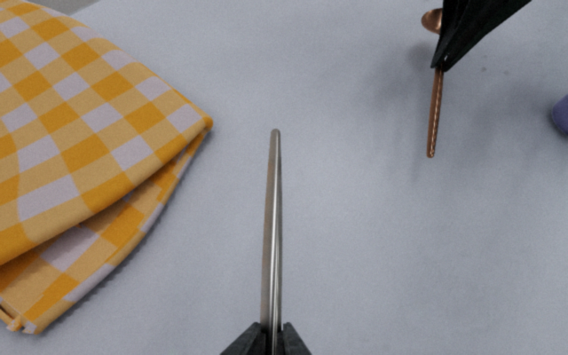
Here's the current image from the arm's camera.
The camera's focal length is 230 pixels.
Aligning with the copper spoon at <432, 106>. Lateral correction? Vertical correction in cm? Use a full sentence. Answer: The end effector points straight at the copper spoon at <432, 106> after shifting 14 cm right and 6 cm up.
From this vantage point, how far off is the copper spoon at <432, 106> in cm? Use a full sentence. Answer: The copper spoon at <432, 106> appears at a camera distance of 21 cm.
